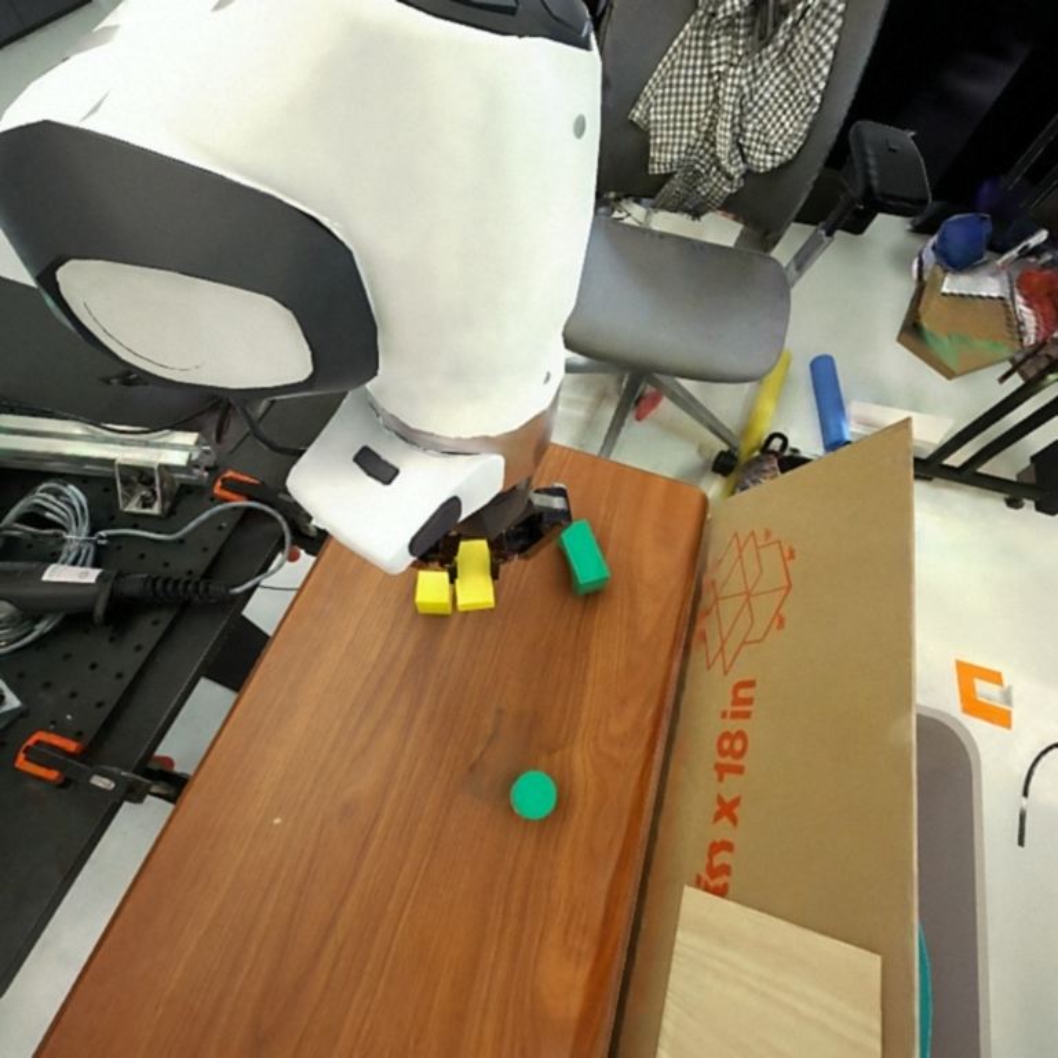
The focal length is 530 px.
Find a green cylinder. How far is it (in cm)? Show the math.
Pixel: (529, 790)
Opposite edges: (516, 812), (550, 778)
Apparent size = sqrt((550 - 516)**2 + (812 - 778)**2) = 48 px
Physical size ~ 3.1 cm
Distance = focal length * physical size / apparent size = 530 * 3.1 / 48 = 34.2 cm
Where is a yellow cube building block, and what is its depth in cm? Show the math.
Pixel: (433, 598)
Opposite edges: (432, 612), (435, 572)
Apparent size = sqrt((435 - 432)**2 + (612 - 572)**2) = 40 px
Physical size ~ 3.6 cm
Distance = focal length * physical size / apparent size = 530 * 3.6 / 40 = 47.7 cm
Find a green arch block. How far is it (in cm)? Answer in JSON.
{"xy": [583, 542], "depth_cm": 48.8}
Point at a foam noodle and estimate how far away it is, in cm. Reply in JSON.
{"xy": [756, 423], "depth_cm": 150.5}
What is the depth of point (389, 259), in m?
0.150
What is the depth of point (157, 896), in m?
0.372
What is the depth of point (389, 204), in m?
0.137
